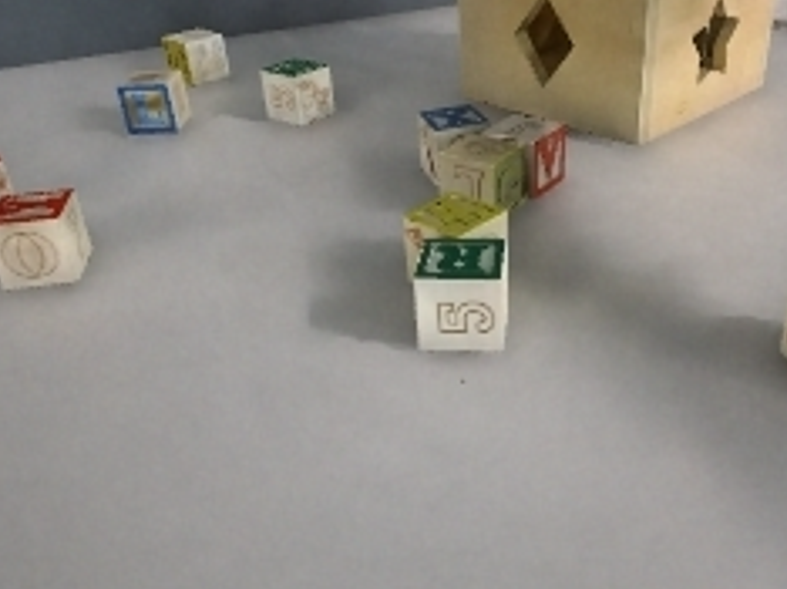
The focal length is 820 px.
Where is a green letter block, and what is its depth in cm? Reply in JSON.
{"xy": [445, 281], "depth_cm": 27.9}
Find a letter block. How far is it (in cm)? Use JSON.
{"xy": [196, 45], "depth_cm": 56.8}
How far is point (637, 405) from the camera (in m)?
0.266
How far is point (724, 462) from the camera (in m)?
0.243
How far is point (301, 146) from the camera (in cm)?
47.3
